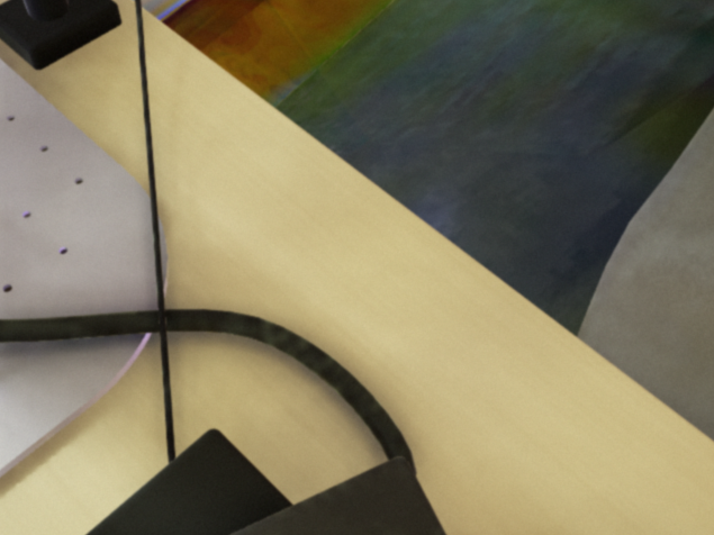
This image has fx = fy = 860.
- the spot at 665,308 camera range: 99.2 cm
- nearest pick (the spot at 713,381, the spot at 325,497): the spot at 325,497
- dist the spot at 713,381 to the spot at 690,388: 4.1 cm
